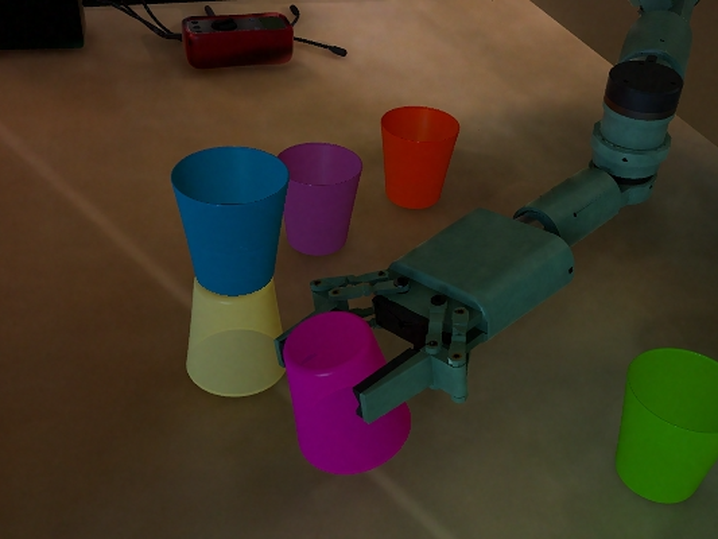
Prompt: What distance separates the spot at pixel <562, 204> from the camera? Report lengths in m. Roughly is fine.
Response: Around 0.63 m.

Prompt: What distance separates the purple plastic cup located at <317, 196> from the camera? Report lengths in m. Roughly is fine.
Response: Around 0.72 m.

Prompt: What distance separates the orange plastic cup located at <426, 135> from the camera? Report lengths in m. Roughly is fine.
Response: Around 0.86 m.

Prompt: What distance separates the red multimeter located at <243, 42> from the camera? Report lengths in m. Roughly is fine.
Response: Around 1.08 m.

Prompt: What distance separates the blue plastic cup located at <226, 249> from the camera? Report lengths in m. Roughly is fine.
Response: Around 0.55 m.

Prompt: What distance separates the magenta plastic cup located at <341, 344> from the camera? Report lengths in m. Roughly is fine.
Response: Around 0.51 m.

Prompt: Find the depth of the pale yellow plastic cup located at <228, 325>. Report lengths in m. Roughly is fine.
Response: Depth: 0.59 m.

